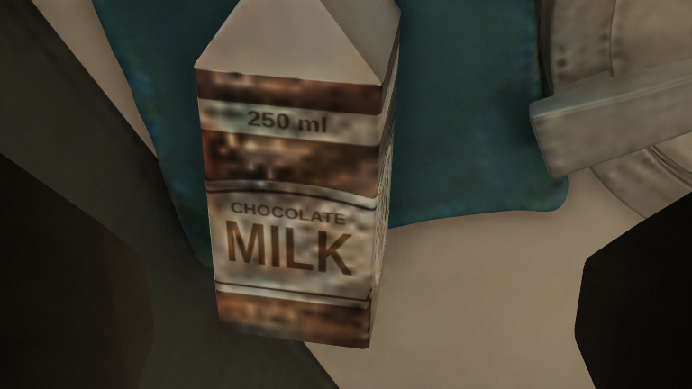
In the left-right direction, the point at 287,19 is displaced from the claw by 1.3 cm to the left.
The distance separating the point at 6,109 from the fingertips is 12.6 cm.
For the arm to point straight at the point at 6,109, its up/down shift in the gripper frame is 1.1 cm down.
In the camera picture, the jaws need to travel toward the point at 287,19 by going up.
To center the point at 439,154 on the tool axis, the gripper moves 2.1 cm to the right and 2.7 cm down.
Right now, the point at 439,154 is 11.0 cm from the gripper tips.
